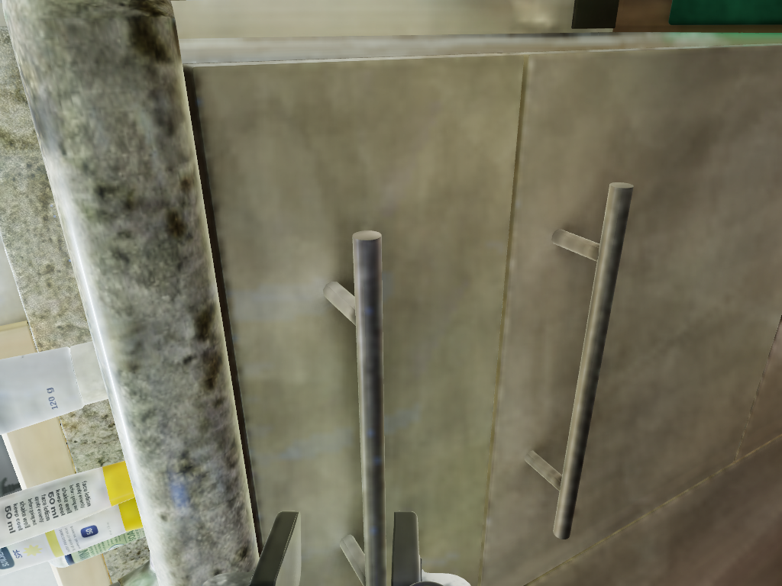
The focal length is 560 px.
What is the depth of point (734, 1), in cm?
74.8
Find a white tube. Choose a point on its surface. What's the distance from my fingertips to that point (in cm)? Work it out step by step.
Where the fingertips would meet: at (347, 542), depth ~ 16.8 cm
White tube: at (18, 523), depth ~ 45.8 cm
Forward = object depth - fingertip depth = 45.8 - 16.8 = 29.0 cm
Right of the fingertips ~ -29.1 cm
Down from the fingertips ~ 11.4 cm
Straight-line distance = sqrt(forward**2 + right**2 + down**2) = sqrt(29.0**2 + (-29.1)**2 + 11.4**2) = 42.6 cm
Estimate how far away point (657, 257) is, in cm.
32.8
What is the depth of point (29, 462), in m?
0.709
